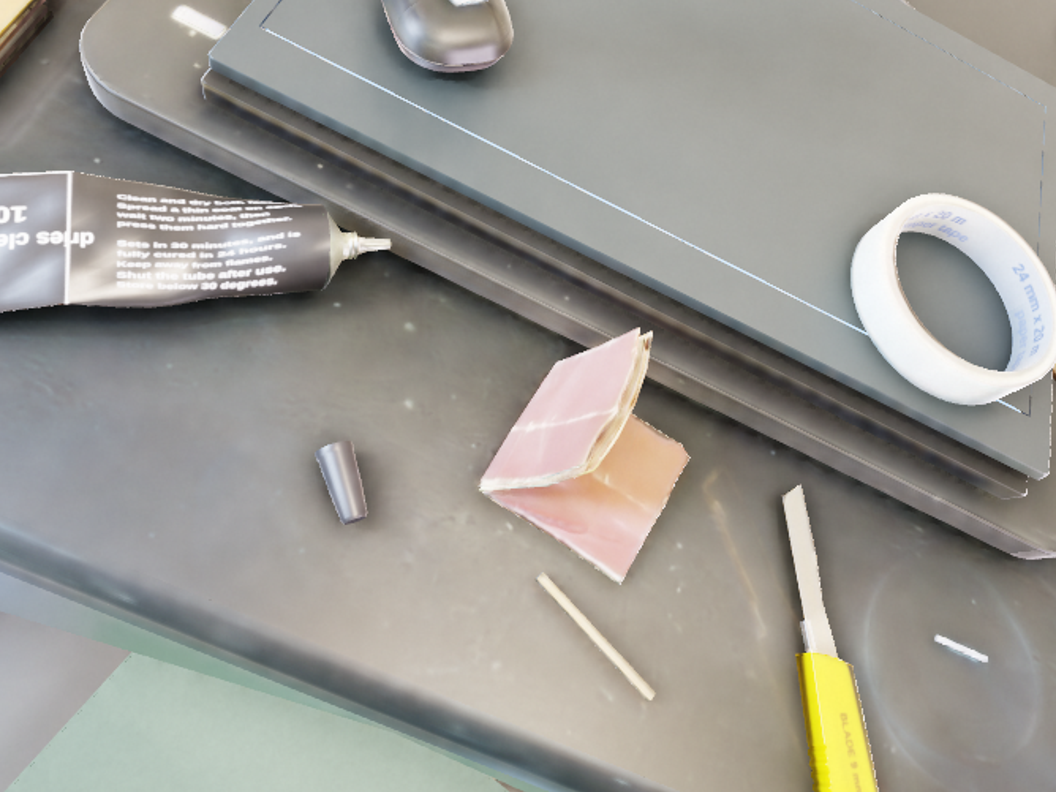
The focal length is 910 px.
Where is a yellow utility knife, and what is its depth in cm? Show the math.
Pixel: (843, 751)
Edges: (803, 706), (858, 694)
Apparent size = √((858 − 803)² + (706 − 694)²) = 56 px
Actual size ≈ 2.1 cm
Depth = focal length × actual size / apparent size = 910 × 2.1 / 56 = 34.1 cm
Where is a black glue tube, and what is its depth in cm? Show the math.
Pixel: (105, 245)
Edges: (173, 188), (177, 304)
Apparent size = √((177 − 173)² + (304 − 188)²) = 116 px
Actual size ≈ 4.3 cm
Depth = focal length × actual size / apparent size = 910 × 4.3 / 116 = 33.7 cm
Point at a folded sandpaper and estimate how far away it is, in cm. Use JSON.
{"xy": [547, 476], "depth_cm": 30.7}
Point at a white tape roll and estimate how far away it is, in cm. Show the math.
Pixel: (946, 383)
Edges: (888, 216), (1024, 385)
Apparent size = √((1024 − 888)² + (385 − 216)²) = 217 px
Actual size ≈ 8.5 cm
Depth = focal length × actual size / apparent size = 910 × 8.5 / 217 = 35.6 cm
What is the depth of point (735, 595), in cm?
35.2
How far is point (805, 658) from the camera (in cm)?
34.3
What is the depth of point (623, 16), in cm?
41.0
